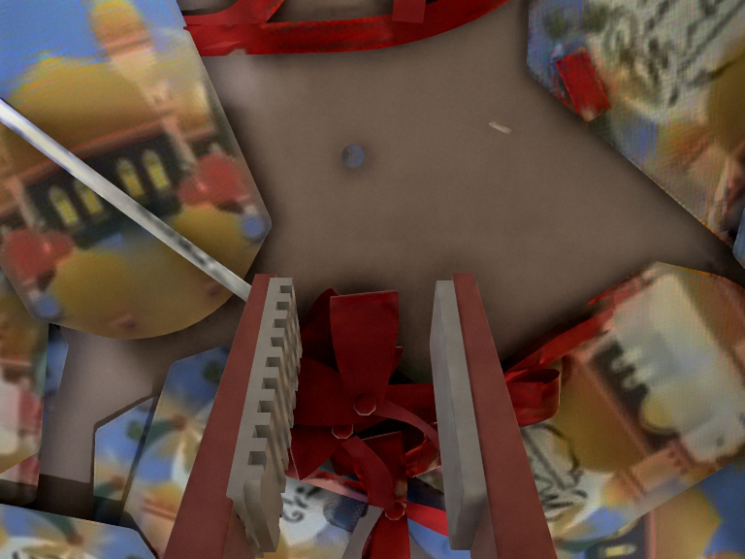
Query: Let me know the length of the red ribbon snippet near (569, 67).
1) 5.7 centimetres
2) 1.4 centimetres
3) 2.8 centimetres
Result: 2) 1.4 centimetres
